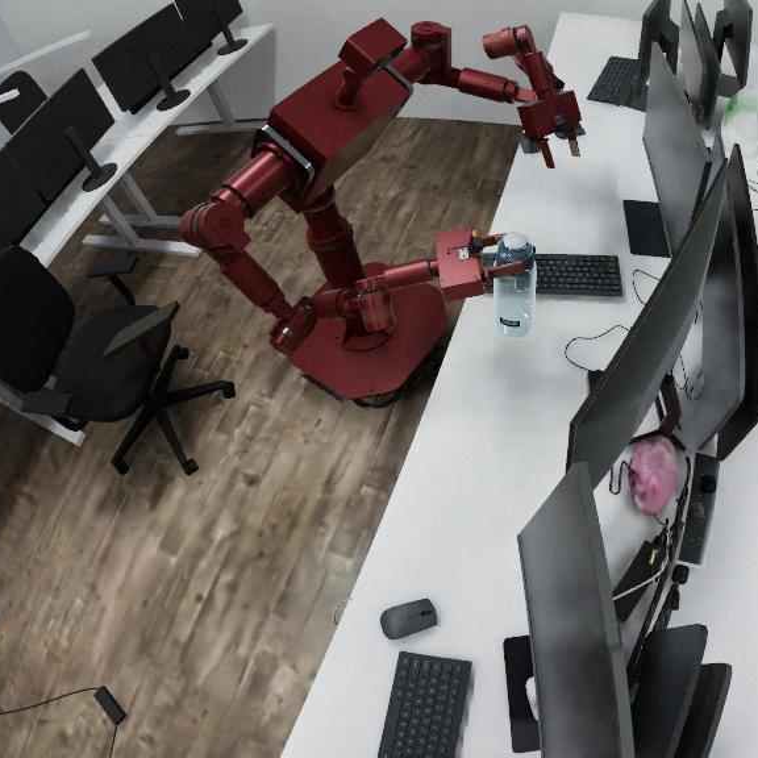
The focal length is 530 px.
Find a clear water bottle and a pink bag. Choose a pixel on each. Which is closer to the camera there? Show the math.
Clear water bottle: pixel (520, 308), depth ~ 101.3 cm
Pink bag: pixel (661, 471), depth ~ 90.5 cm
Compare the depths: 90.5 < 101.3
Closer to the camera: pink bag
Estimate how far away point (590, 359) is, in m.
1.11
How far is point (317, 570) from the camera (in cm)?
176.7
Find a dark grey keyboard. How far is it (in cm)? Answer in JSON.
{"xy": [583, 277], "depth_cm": 119.7}
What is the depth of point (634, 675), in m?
0.72
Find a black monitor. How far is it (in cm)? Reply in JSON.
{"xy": [677, 191], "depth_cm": 97.9}
